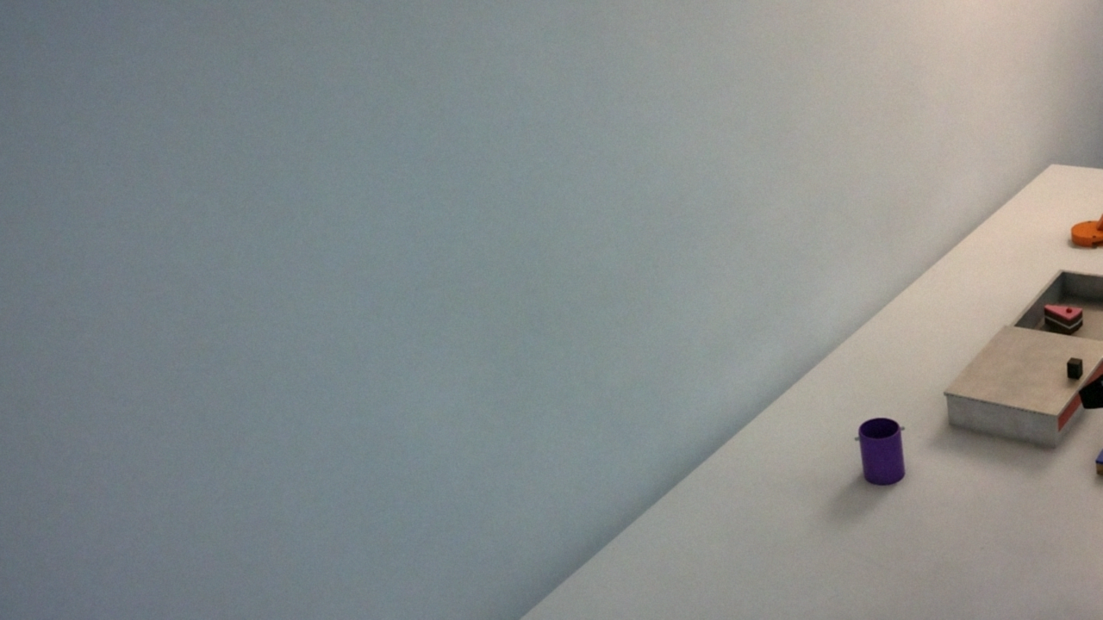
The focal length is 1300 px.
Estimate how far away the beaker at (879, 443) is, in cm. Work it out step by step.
Physical span ≈ 8.2 cm
Edges: (879, 417), (880, 485)
Span in pixels = √((880 - 879)² + (485 - 417)²) = 68 px
Distance from the camera = focal length · physical span / span in pixels = 1300 · 8.2 / 68 = 156.8 cm
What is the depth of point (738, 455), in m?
1.687
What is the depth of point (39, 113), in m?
0.991
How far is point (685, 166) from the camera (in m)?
1.558
